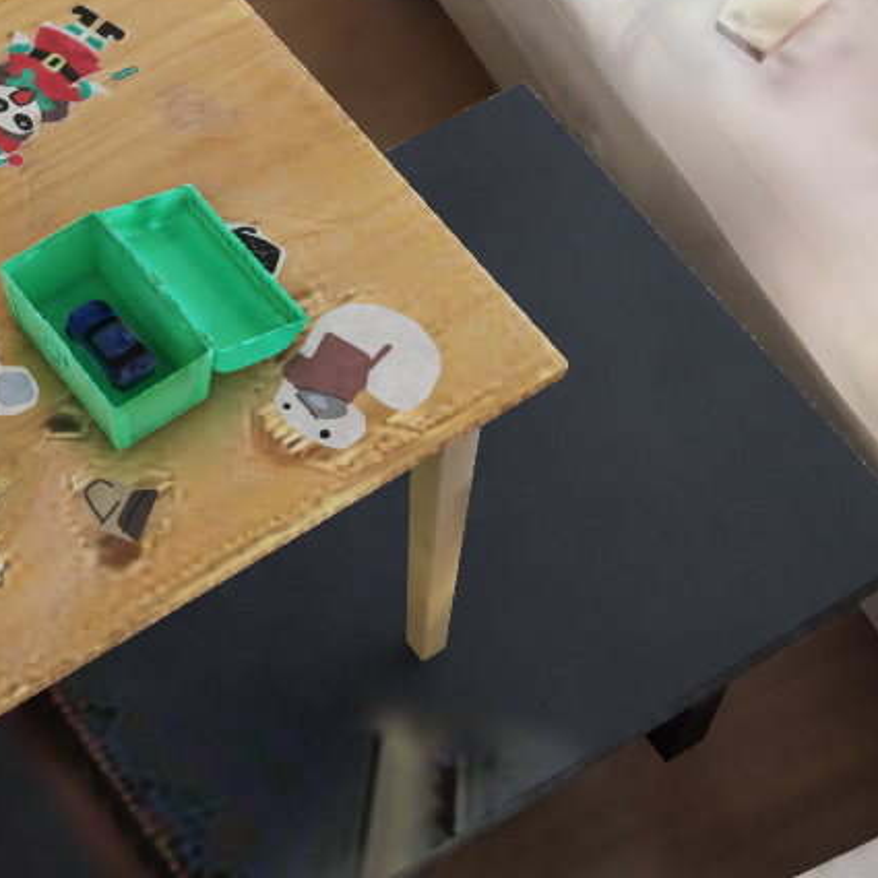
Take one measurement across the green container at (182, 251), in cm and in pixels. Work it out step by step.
Physical span ≈ 14.2 cm
Opposite edges: (94, 210), (208, 392)
Span in pixels = √((208 - 94)² + (392 - 210)²) = 215 px
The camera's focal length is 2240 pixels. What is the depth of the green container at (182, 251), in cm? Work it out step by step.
Depth = focal length · physical span / span in pixels = 2240 · 14.2 / 215 = 147.9 cm
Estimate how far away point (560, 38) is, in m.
2.536
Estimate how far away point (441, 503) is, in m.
1.637
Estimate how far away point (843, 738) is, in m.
2.332
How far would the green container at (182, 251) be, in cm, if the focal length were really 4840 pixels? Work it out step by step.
Depth = focal length · physical span / span in pixels = 4840 · 14.2 / 215 = 319.7 cm
